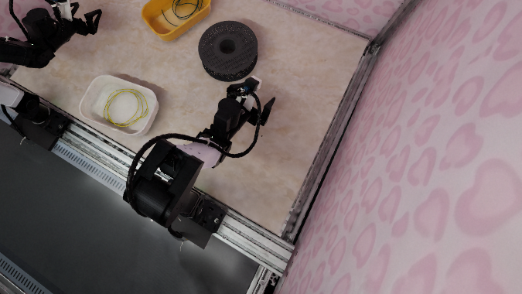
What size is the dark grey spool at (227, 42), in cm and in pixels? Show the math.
Actual size ≈ 20.7 cm
Edges: (227, 21), (227, 81)
Apparent size = 81 - 21 = 60 px
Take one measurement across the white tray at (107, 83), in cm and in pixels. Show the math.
Actual size ≈ 24.9 cm
Edges: (85, 92), (154, 118)
Apparent size = √((154 - 85)² + (118 - 92)²) = 74 px
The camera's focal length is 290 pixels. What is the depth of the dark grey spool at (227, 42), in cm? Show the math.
Depth = focal length × actual size / apparent size = 290 × 20.7 / 60 = 100.0 cm
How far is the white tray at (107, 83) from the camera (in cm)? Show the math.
Depth = focal length × actual size / apparent size = 290 × 24.9 / 74 = 97.6 cm
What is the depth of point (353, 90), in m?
0.98
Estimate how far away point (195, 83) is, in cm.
100.4
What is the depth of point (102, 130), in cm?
98.4
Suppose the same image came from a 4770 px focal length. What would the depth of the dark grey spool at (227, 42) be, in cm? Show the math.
Depth = focal length × actual size / apparent size = 4770 × 20.7 / 60 = 1645.7 cm
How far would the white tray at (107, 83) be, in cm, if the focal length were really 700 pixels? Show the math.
Depth = focal length × actual size / apparent size = 700 × 24.9 / 74 = 235.5 cm
